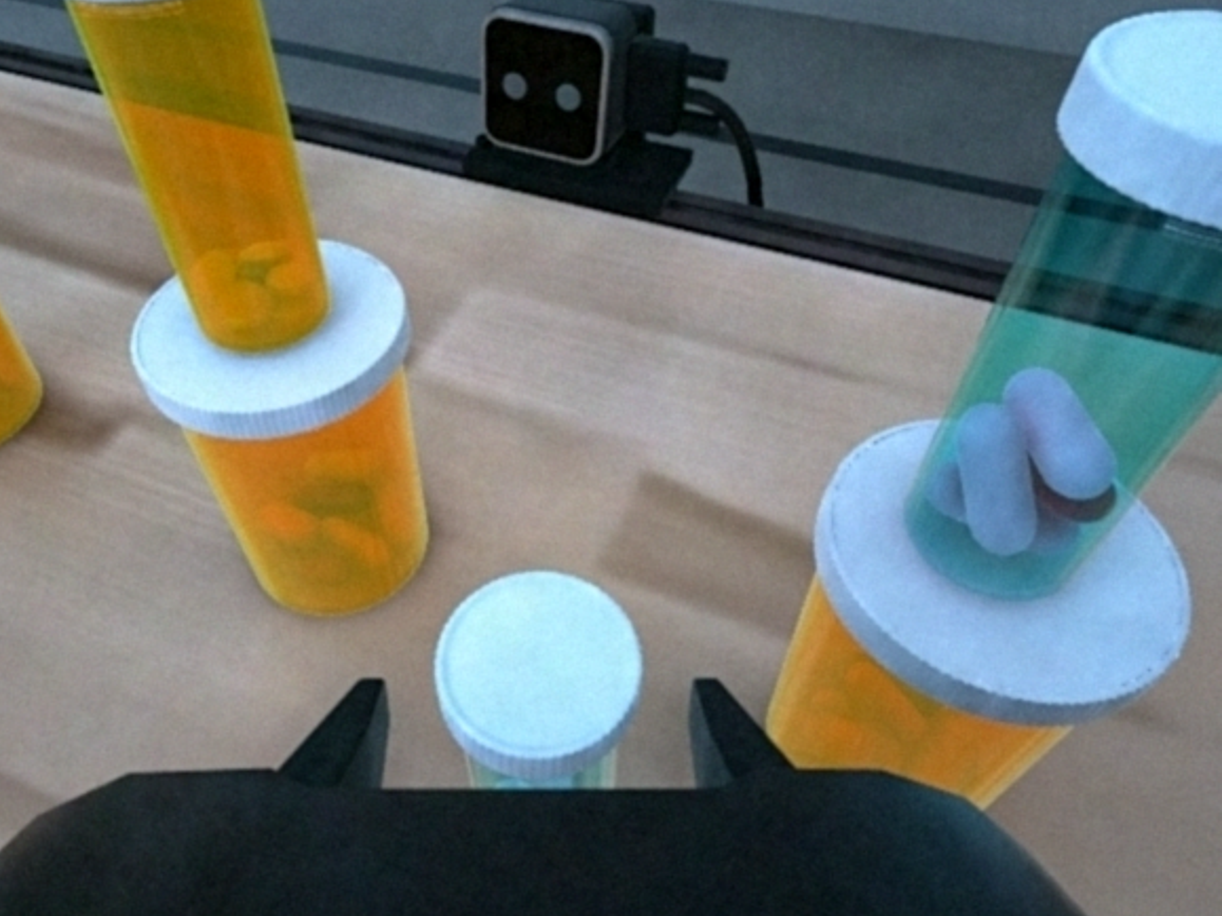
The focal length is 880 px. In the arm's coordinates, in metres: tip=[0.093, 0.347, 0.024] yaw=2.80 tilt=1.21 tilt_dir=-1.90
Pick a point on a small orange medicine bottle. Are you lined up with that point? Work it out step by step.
Small orange medicine bottle: pixel (197, 47)
Where the gripper would land if lowered vertically: (541, 764)
Gap right in the image ~ -0.040 m
Gap up in the image ~ 0.042 m
Image right, in the arm's axes = (cos(yaw), sin(yaw)) = (cos(2.80), sin(2.80)) = (-0.942, 0.335)
Image up, in the arm's axes = (-sin(yaw), cos(yaw)) = (-0.335, -0.942)
Move = gap right * image right + gap up * image up = -0.040 * (-0.942, 0.335) + 0.042 * (-0.335, -0.942) = (0.024, -0.053) m
Target = tip + move = (0.093, 0.347) + (0.024, -0.053) = (0.117, 0.294) m
Length of the move = sqrt(0.024**2 + (-0.053)**2) = 0.058 m
Lined up (within 0.02 m)? 0.058 >= 0.02, so no
